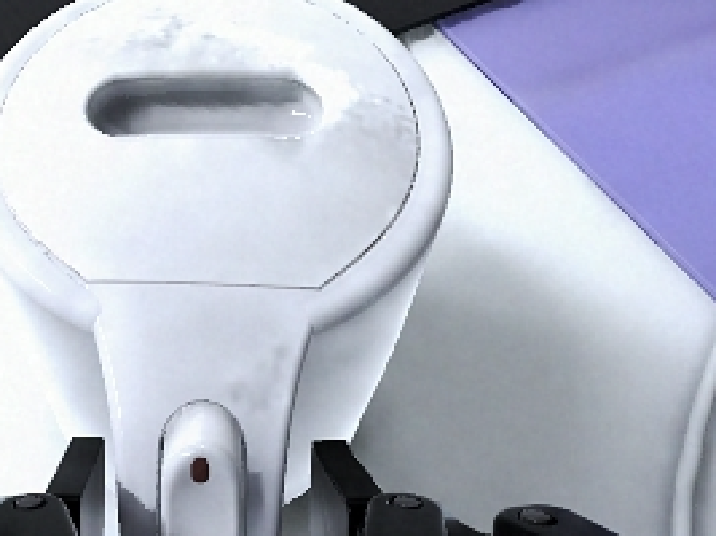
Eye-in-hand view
Which has more distance from the camera: the purple mat near (695, 57) or the kettle cable near (687, 483)? Reply in plain English.
The purple mat is deeper.
how far away is pixel (36, 247) from the camera in this shot
Report lengths in centimetres. Reply in plain English.
Depth: 15.5 centimetres.
I want to know how far the white electric kettle near (154, 304) is from the camera. Report lengths in centimetres. Reply in plain English.
Close to 15.3 centimetres.
Please tell me the depth of pixel (358, 266) as seen from the camera. Report lengths in centimetres. Reply in plain English.
Pixel (358, 266) sits about 16.7 centimetres away.
Quick one: depth of pixel (612, 290)? Report lengths in centimetres. Reply in plain English.
I'd estimate 37.0 centimetres.
Which object has the greater depth, pixel (240, 494) or pixel (358, 381)? Reply in plain English.
Pixel (358, 381) is more distant.
